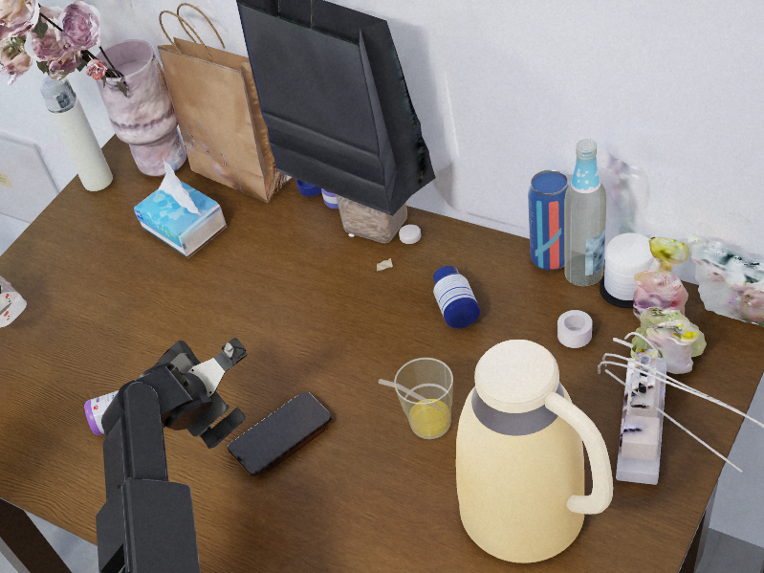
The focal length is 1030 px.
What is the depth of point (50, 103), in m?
1.890
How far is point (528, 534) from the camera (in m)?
1.321
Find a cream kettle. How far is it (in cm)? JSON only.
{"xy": [540, 506], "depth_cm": 127.6}
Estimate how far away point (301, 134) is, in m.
1.671
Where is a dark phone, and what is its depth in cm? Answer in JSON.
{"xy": [295, 423], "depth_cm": 157.9}
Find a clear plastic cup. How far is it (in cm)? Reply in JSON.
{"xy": [1, 313], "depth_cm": 174.7}
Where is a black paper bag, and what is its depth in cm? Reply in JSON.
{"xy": [343, 114], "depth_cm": 156.1}
